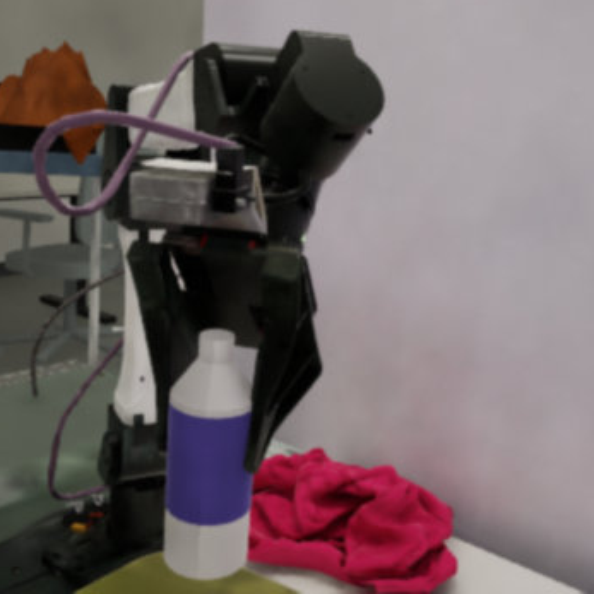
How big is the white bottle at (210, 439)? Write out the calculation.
True size ≈ 14.5 cm
Opposite edges: (205, 580), (215, 329)
Size in pixels = √((215 - 205)² + (580 - 329)²) = 251 px
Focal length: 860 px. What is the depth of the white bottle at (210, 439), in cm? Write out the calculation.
Depth = focal length · true size / size in pixels = 860 · 14.5 / 251 = 49.7 cm
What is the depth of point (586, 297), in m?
0.884
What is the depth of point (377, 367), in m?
1.072
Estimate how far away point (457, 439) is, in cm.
100.5
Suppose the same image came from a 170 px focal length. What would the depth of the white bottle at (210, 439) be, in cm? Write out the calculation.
Depth = focal length · true size / size in pixels = 170 · 14.5 / 251 = 9.8 cm
